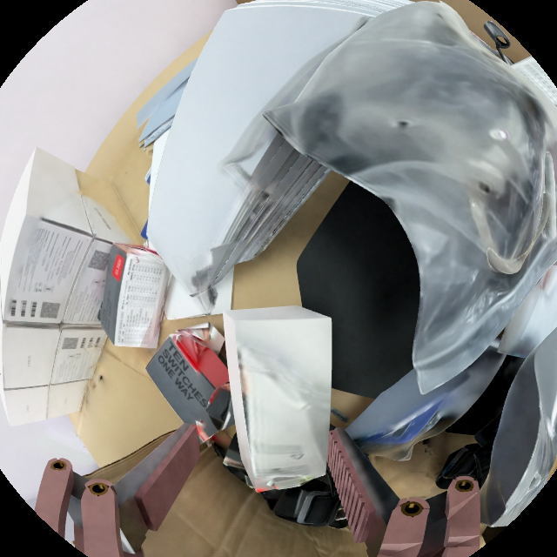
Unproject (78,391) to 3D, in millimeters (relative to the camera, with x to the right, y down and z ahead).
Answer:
(-347, 196, 264)

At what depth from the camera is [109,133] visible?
358 mm

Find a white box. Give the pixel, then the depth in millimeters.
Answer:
(63, 230), 142 millimeters

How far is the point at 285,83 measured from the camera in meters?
0.077

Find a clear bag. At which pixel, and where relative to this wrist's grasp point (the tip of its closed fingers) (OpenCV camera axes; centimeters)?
(484, 203), offset (6.2, -10.3, -5.7)

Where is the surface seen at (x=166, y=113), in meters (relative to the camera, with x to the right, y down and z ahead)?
(-0.154, -0.227, 0.237)

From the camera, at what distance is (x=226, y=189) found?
0.402 feet

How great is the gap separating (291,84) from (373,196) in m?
0.073

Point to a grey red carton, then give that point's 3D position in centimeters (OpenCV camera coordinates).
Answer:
(127, 271), at (-14.4, -0.6, 19.0)

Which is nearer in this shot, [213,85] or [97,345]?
[213,85]

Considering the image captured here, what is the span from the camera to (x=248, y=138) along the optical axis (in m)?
0.101

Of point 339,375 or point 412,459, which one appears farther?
point 412,459

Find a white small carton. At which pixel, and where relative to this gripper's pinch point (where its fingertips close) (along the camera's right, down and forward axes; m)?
(272, 429), offset (0.005, -0.015, -0.009)

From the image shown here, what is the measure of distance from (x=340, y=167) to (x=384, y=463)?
238 mm

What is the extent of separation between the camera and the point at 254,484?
0.088 metres

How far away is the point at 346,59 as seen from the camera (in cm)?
5.5

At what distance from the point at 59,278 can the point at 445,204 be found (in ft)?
0.951

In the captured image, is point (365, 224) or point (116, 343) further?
point (116, 343)

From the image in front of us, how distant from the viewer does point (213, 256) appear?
0.163m

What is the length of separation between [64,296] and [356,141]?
289 millimetres

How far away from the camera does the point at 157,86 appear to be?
33.0cm
